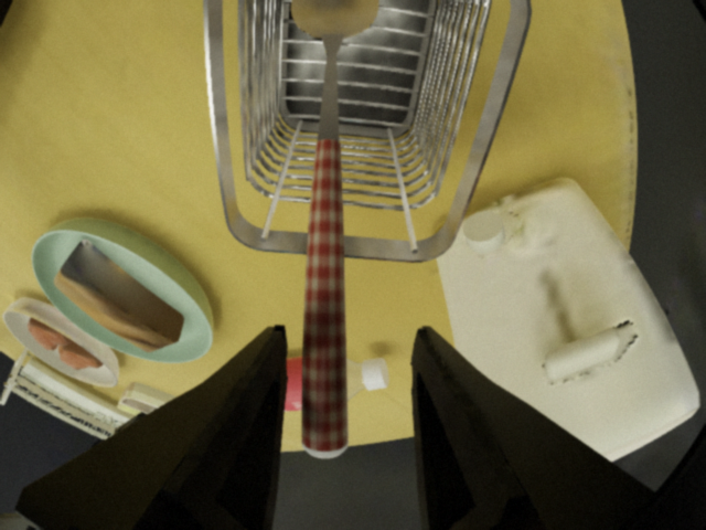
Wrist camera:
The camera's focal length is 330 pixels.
Operator: I'd like to know the distance between the point at (324, 347) and the brown rectangular block at (97, 288). Answer in centimeters.
Robot: 24.6
Operator: Depth of the brown rectangular block at (97, 288) from the viewer? Answer in centimeters.
Robot: 22.1
Operator: Which is the more faraway one, the white dish rack at (55, 402) or the metal wire basket at (399, 27)?
Robot: white dish rack
Operator: What's the 3D distance the white dish rack at (55, 402) to the metal wire basket at (399, 27)? Answer in centimeters.
Robot: 79.0
Operator: What's the range from the camera to the point at (91, 527)? Answer in centimeters.
Robot: 2.2
Operator: So how far away from us is the spoon at (329, 223) in this picture? Answer in centimeters.
Robot: 9.1
Operator: How much distance separates the camera from the point at (267, 347)? Answer in centimeters.
Robot: 8.1
Operator: Which one's nearer, the point at (477, 275) or the point at (324, 347)?
Robot: point at (324, 347)
